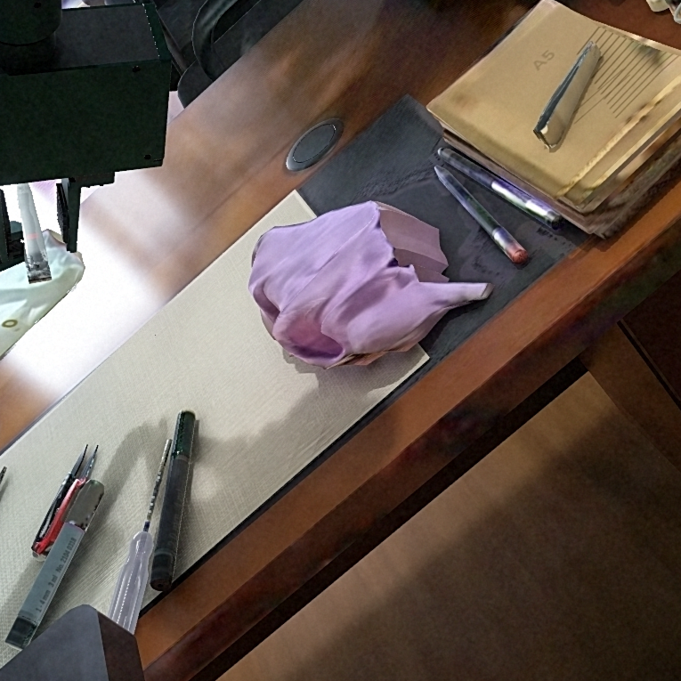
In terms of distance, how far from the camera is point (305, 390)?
735mm

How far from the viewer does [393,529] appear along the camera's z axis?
148.2cm

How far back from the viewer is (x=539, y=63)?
0.741m

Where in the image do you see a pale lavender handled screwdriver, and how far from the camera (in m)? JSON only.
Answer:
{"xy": [125, 589], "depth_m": 0.687}

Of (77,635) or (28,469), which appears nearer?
(77,635)

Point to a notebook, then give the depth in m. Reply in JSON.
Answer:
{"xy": [491, 96], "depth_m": 0.752}

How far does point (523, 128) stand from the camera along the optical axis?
2.308 ft

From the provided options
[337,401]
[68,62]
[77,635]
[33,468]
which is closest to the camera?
[77,635]

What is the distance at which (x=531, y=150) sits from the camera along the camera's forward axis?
2.240 ft

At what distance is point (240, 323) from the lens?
2.767ft

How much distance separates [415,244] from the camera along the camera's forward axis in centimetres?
71.9

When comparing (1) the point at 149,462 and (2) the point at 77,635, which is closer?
(2) the point at 77,635

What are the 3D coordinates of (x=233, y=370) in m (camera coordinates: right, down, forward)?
(-0.079, 0.022, 0.806)

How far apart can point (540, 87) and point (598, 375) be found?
69.6 centimetres

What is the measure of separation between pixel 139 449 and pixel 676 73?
0.454 metres

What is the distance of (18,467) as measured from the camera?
0.919 meters

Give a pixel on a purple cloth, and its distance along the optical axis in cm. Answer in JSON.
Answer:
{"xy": [372, 257], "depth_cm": 70.0}

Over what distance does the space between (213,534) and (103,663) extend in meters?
0.448

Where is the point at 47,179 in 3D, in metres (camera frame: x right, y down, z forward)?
(-0.168, -0.093, 0.629)

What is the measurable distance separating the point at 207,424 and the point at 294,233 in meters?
0.149

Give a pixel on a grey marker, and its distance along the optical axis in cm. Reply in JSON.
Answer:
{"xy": [47, 583], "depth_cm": 75.3}
